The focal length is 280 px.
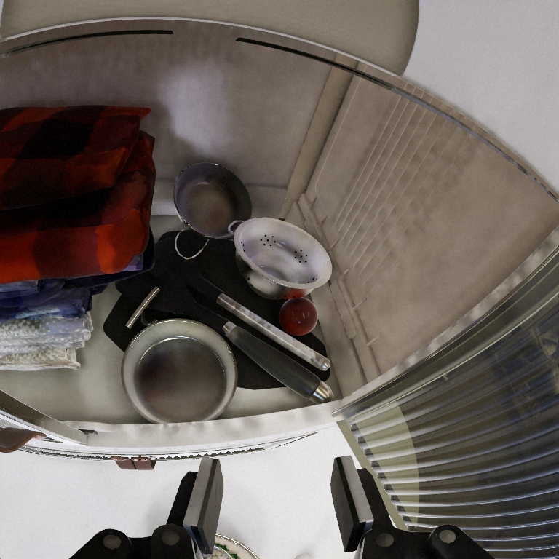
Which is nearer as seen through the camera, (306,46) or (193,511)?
(193,511)

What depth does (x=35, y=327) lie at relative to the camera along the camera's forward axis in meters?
0.144

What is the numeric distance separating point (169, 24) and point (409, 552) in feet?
1.165

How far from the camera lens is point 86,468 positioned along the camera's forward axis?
319 millimetres

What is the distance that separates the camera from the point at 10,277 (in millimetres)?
109

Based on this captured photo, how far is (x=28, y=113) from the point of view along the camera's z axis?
131 millimetres

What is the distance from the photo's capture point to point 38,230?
114 millimetres

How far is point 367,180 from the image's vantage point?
0.234 meters

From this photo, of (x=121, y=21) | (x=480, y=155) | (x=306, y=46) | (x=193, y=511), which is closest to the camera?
(x=193, y=511)

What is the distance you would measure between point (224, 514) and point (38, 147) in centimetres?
52.9

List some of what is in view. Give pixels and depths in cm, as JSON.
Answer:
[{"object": "dark red ball", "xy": [298, 324], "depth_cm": 25.5}, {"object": "small dark pan", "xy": [199, 193], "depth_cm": 28.8}, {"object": "small metallic pan", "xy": [164, 365], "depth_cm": 22.3}, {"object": "red plaid cloth", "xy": [74, 144], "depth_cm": 13.6}, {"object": "dark grey handled utensil", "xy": [298, 376], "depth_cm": 21.6}, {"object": "small colander", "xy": [295, 264], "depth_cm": 30.9}]

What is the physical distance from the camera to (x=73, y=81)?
6.80 inches

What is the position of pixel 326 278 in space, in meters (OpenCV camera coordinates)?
(0.044, -0.001, 0.261)

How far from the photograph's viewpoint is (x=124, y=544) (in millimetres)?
44

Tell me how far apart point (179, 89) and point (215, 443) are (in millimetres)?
309

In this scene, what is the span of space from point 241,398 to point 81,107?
11.08 inches

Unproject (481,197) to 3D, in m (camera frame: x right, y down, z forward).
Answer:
(0.118, -0.048, 0.129)

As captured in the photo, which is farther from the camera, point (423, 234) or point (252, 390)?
point (252, 390)
